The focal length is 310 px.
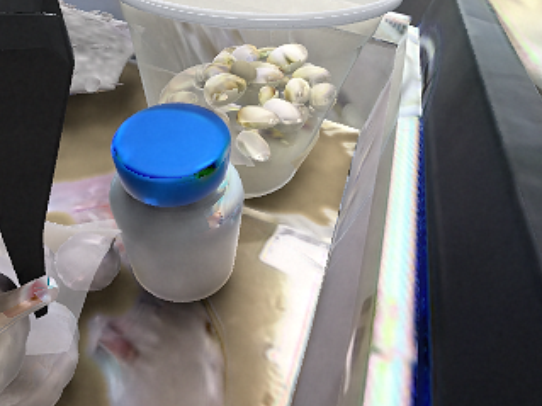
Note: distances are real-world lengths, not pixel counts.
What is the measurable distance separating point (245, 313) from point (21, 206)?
141mm

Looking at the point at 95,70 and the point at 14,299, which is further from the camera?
the point at 95,70

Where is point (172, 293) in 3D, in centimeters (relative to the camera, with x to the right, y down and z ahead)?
(-5.4, 4.9, 15.9)

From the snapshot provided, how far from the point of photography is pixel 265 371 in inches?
6.35

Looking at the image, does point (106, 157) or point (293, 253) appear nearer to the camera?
point (293, 253)

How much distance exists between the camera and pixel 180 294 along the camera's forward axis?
161 millimetres

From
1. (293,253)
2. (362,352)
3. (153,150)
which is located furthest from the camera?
(293,253)

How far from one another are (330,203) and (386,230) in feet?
0.460

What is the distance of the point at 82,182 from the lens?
214mm

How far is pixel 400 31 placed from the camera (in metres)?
0.268

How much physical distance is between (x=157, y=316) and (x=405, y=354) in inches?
5.10

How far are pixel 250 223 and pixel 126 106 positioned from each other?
0.589ft

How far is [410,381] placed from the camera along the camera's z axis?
81 mm

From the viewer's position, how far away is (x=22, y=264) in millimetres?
66

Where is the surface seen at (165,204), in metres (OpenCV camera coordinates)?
(-0.040, 0.001, 0.111)

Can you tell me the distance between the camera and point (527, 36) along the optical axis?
0.678 ft

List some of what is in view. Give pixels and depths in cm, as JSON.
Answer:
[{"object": "clear tub", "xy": [272, 11], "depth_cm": 14.8}, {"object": "white container", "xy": [155, 238], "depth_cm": 12.0}]

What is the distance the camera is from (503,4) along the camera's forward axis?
0.205m
